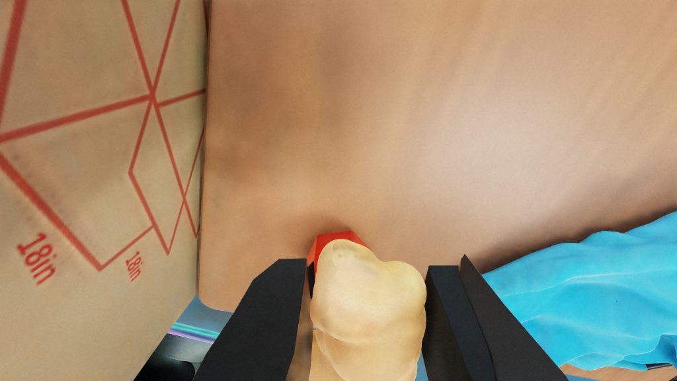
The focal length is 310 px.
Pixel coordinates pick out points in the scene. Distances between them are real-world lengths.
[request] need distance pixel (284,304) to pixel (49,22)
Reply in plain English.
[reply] That's roughly 0.072 m.
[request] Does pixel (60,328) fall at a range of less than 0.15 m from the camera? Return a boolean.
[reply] True
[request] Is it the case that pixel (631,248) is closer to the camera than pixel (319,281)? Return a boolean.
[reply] False
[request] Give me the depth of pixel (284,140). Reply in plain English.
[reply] The camera is 0.133 m from pixel (284,140).
